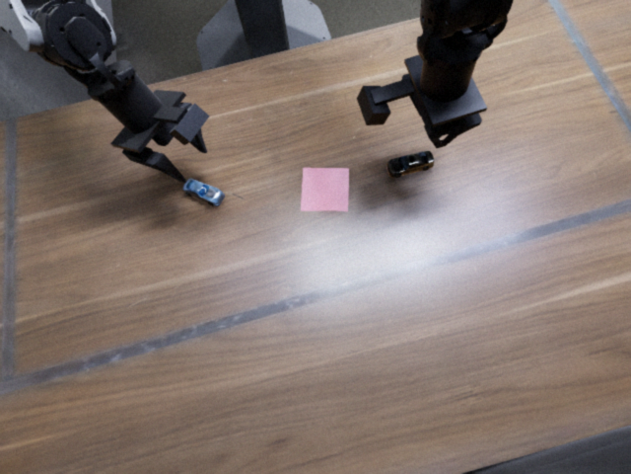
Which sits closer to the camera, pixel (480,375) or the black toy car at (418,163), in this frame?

pixel (480,375)

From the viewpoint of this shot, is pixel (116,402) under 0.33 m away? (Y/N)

N

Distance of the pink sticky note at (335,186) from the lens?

around 0.631 m

